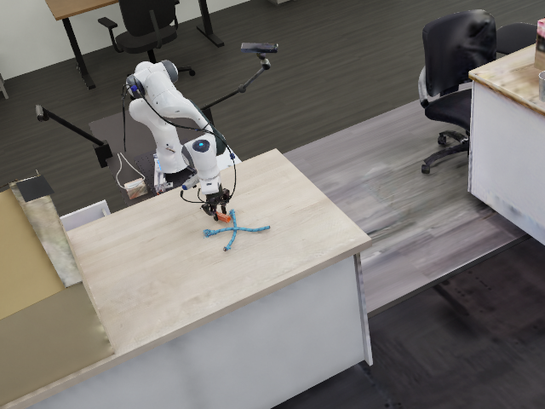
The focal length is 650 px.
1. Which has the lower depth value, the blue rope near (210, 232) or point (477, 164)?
The blue rope near (210, 232) is in front.
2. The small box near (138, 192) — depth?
Somewhere near 316 centimetres.
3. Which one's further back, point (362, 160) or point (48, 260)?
Point (362, 160) is more distant.
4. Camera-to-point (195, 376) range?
Roughly 250 centimetres from the viewpoint.
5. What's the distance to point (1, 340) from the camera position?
That's 198 centimetres.
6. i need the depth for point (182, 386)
250 centimetres or so.
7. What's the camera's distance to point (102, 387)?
232 centimetres.
